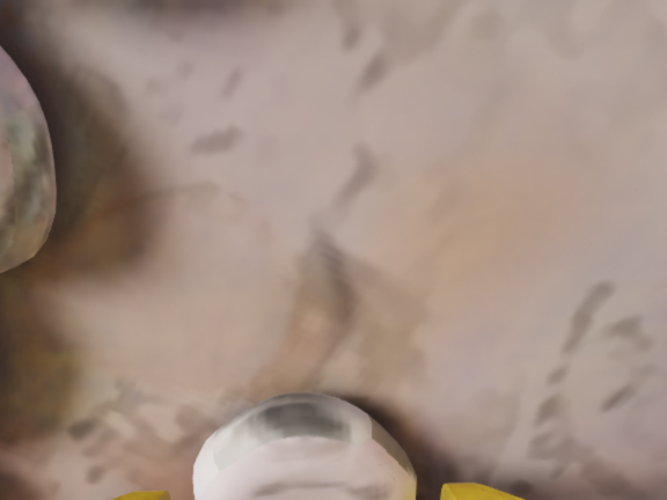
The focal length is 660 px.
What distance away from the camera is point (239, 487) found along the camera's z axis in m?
0.086

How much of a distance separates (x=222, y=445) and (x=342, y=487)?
1.7cm

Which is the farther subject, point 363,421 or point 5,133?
point 363,421

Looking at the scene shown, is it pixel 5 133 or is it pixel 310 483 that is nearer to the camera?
pixel 5 133

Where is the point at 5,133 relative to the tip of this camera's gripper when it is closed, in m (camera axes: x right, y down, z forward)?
(-0.028, -0.050, -0.032)

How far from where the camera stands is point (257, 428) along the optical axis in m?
0.086

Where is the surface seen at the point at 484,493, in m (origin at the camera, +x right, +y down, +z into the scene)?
(0.020, 0.032, 0.088)

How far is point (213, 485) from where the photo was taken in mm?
87

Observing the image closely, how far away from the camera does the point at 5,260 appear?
71 mm

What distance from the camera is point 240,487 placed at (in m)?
0.086

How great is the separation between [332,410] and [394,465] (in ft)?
0.038

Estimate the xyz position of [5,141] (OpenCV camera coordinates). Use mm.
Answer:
(-32, -11, 65)

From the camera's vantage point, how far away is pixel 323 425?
0.086m

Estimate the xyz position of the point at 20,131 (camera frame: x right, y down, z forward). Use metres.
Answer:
(-0.031, -0.012, 0.066)

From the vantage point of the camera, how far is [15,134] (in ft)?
0.215

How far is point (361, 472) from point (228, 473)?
17 mm

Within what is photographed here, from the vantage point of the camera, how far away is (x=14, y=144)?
0.065 m

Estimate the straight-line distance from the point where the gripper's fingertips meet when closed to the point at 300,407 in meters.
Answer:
0.020

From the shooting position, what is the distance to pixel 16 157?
2.60 inches
